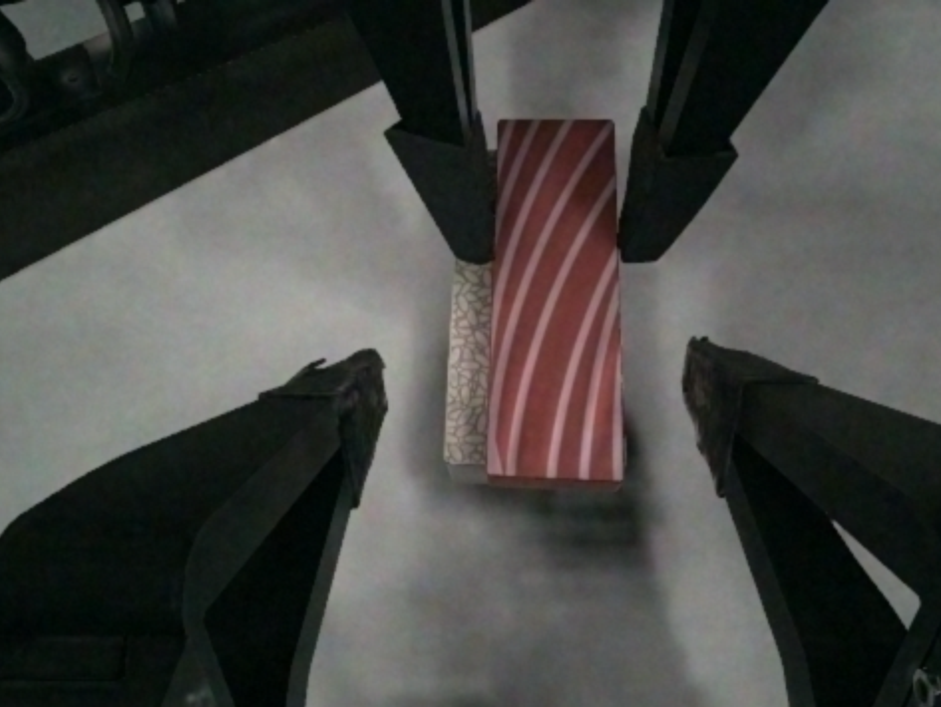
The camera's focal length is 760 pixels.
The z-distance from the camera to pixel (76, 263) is 188 millimeters.
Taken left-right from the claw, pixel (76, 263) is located 112 millimeters left.
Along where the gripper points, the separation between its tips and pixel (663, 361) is 23 millimeters.
